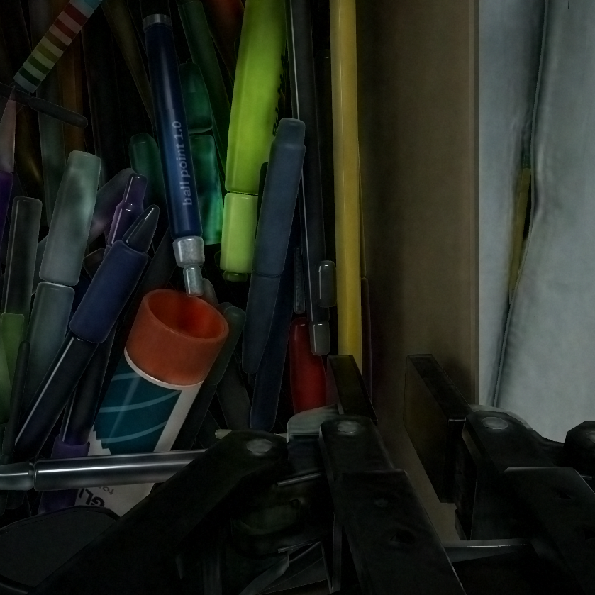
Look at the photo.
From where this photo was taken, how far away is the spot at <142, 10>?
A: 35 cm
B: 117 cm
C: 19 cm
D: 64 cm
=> C
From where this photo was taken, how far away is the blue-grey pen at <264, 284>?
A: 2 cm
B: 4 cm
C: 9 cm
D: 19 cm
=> D
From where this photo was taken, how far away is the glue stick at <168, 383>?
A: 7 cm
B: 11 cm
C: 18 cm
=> C
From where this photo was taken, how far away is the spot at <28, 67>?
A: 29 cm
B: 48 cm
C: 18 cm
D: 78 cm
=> C
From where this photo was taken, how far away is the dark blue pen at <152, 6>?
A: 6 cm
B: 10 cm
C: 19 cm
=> C
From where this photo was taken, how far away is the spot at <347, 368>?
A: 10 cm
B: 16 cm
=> B
